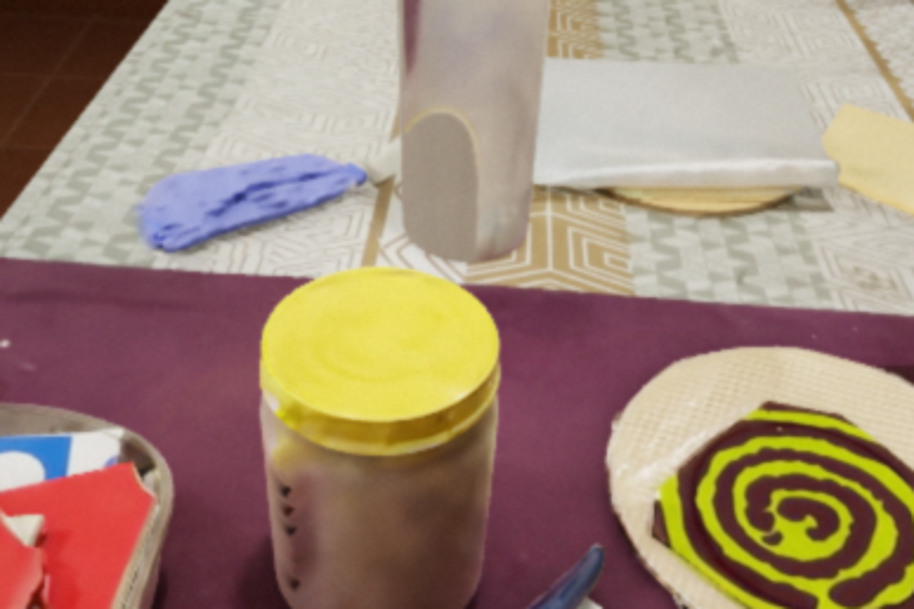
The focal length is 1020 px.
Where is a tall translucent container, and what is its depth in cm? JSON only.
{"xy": [449, 74], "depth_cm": 57.6}
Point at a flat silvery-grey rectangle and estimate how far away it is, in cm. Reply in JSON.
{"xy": [629, 147], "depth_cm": 74.6}
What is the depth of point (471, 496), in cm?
39.0
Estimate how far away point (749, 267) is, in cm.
66.8
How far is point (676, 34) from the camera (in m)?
0.973
